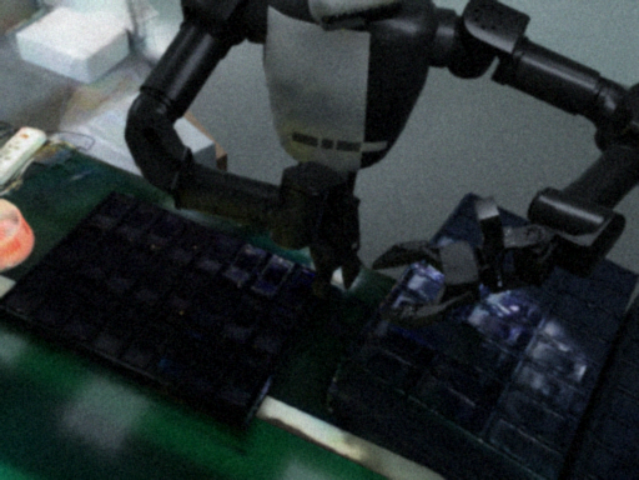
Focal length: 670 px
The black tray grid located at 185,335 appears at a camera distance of 1.30 metres.
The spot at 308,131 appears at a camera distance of 1.27 metres.
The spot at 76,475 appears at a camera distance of 1.13 metres.
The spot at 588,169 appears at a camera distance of 1.08 metres.
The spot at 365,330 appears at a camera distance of 1.20 metres.
